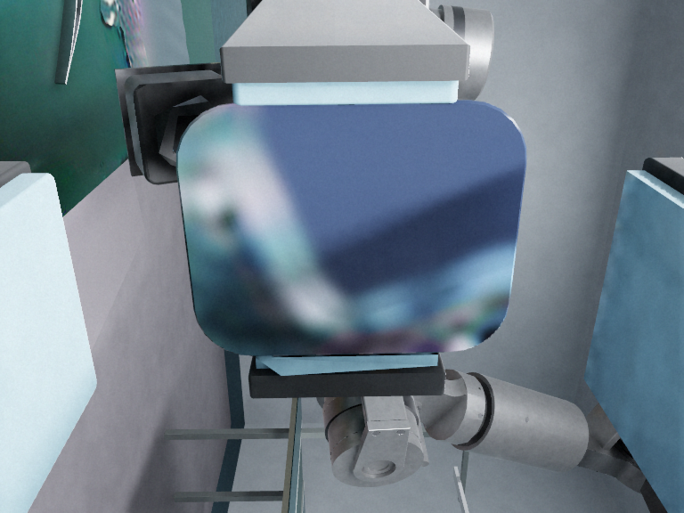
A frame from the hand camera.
**Does the tweezers near (x=68, y=27) appear deeper in the image than the glossy rounded-square plate near (x=258, y=199)?**
Yep

**Range to point (x=206, y=81) (mm)?**
About 143 mm

**point (x=279, y=51) vs point (x=145, y=77), which is further away**
Point (x=145, y=77)

**Check: point (x=344, y=387) nearer than 200 mm to camera?**
Yep

**how far away is the glossy rounded-square plate near (x=258, y=199) from the tweezers near (x=68, y=27)
Report lengths in mm.**
About 411 mm

**Point (x=260, y=175) is less than 100 mm from camera, true?**
Yep

**I want to know how far point (x=264, y=245) is from the camera. Report lengths in mm.**
About 85 mm

